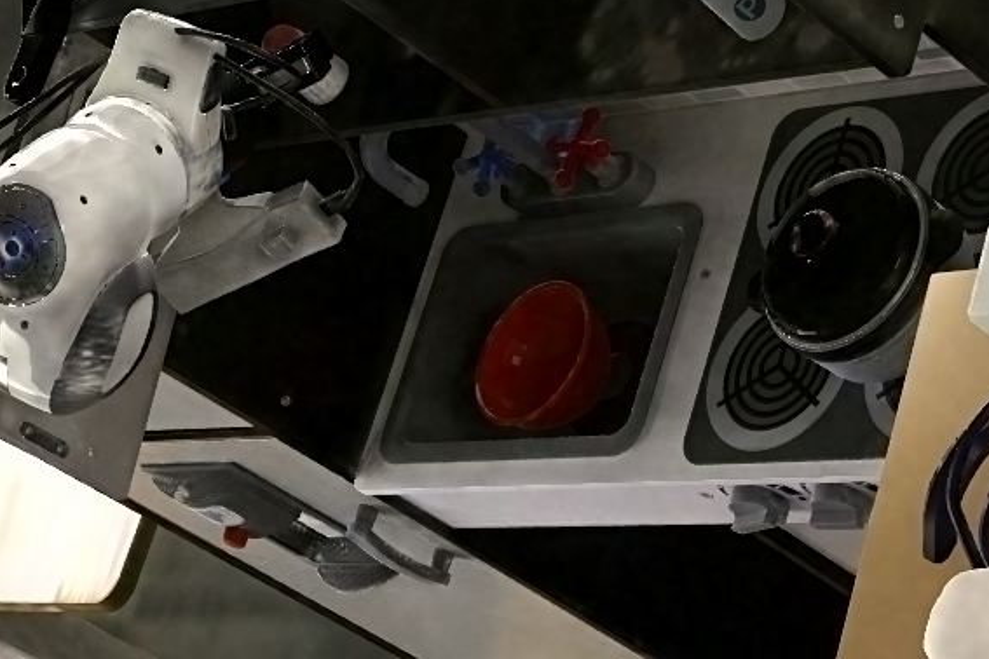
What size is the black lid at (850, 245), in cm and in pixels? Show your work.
Real size ~ 11.9 cm
Edges: (772, 324), (911, 185)
Apparent size = sqrt((911 - 772)**2 + (324 - 185)**2) = 197 px
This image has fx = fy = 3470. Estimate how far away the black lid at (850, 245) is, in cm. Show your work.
Distance from the camera = focal length * real size / apparent size = 3470 * 11.9 / 197 = 209.6 cm
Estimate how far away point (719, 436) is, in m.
2.188
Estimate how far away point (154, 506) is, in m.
2.632
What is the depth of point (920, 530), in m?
1.364
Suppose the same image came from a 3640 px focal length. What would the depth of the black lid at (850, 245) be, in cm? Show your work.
Distance from the camera = focal length * real size / apparent size = 3640 * 11.9 / 197 = 219.9 cm
